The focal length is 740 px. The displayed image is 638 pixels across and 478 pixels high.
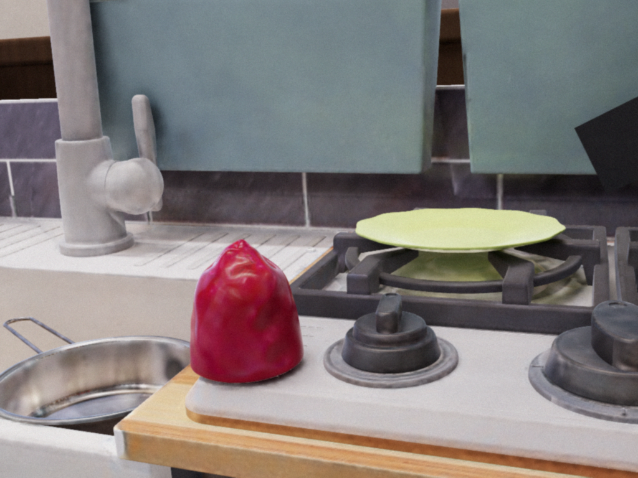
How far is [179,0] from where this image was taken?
453mm

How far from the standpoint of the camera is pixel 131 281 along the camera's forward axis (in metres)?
0.439

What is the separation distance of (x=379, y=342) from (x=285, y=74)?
0.241 m

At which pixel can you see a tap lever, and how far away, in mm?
[140,183], 466 mm

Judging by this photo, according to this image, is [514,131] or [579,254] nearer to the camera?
[579,254]

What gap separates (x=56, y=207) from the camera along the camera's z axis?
0.587 meters

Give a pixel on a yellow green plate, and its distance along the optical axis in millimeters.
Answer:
(460, 236), 357 millimeters

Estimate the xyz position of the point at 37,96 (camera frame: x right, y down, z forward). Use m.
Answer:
(-0.282, -0.143, 0.740)

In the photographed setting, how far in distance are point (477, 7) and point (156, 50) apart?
20.4 centimetres

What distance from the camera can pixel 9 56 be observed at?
72.1 centimetres

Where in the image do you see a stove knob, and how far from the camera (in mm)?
(383, 330), 258 mm

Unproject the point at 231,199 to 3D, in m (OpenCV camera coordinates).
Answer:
(-0.063, -0.028, 0.532)

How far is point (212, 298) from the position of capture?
10.03 inches

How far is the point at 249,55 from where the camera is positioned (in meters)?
0.454

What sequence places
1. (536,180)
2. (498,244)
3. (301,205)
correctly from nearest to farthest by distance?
(498,244), (536,180), (301,205)

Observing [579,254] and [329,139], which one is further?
[329,139]

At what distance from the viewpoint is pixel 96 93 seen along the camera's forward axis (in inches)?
18.78

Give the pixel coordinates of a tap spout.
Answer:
(78, 33)

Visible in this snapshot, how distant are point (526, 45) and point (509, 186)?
0.097 meters

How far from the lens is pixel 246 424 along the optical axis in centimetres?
25.1

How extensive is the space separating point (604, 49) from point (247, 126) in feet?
0.709
